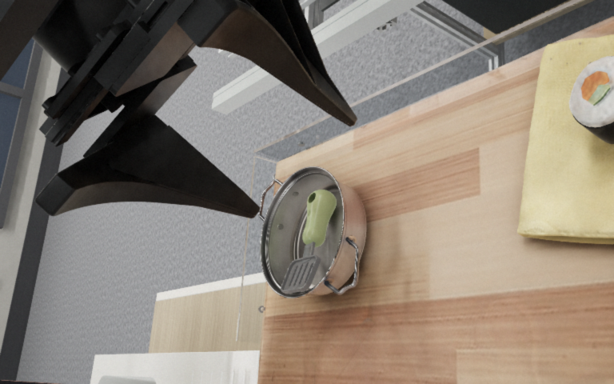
> Work out which of the spot at pixel column 359, row 145 and the spot at pixel column 457, row 47 is closer to the camera.
Pretty sure it's the spot at pixel column 359, row 145.
> What is the direct line distance between the spot at pixel column 491, row 145 and the spot at pixel column 208, row 186?
It comes to 16.7 cm.
> Is the spot at pixel column 208, row 186 in excess of 20 cm from the lens? Write 1 for yes and 0 for no.
1
> Depth reading at the spot at pixel column 491, row 145?
About 36.6 cm from the camera.
> Estimate the camera's range to the spot at pixel column 258, row 0.
It's roughly 28.7 cm from the lens.
> Estimate the camera's range to the spot at pixel column 202, row 130.
Around 213.7 cm.
